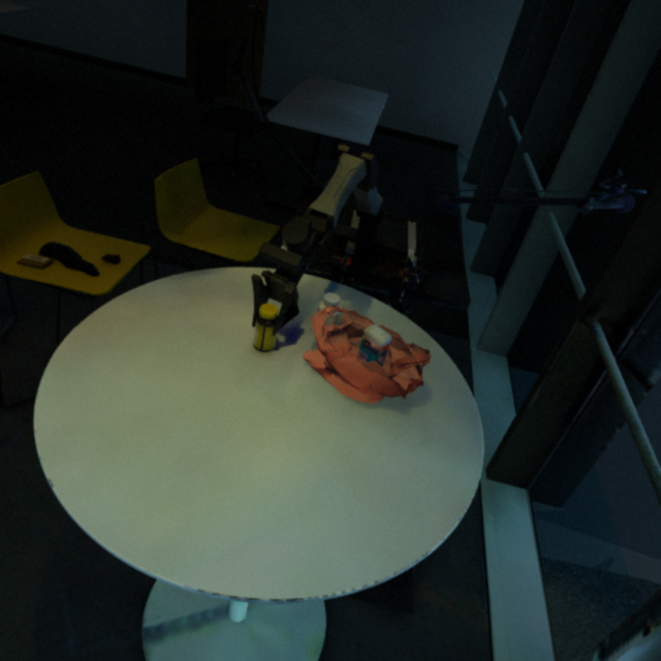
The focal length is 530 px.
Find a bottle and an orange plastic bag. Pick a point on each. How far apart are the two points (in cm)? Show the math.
Bottle: at (262, 332), depth ≈ 115.7 cm
Orange plastic bag: at (336, 340), depth ≈ 120.1 cm
Gap across the image ≈ 16.2 cm
Depth gap = 120.1 - 115.7 = 4.4 cm
Straight-line distance = √(gap across the image² + depth gap²) = √(16.2² + 4.4²) = 16.8 cm
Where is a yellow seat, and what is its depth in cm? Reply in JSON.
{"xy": [23, 235], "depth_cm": 194.1}
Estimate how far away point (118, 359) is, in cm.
109.4
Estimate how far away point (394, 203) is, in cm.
206.6
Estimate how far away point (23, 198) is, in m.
1.931
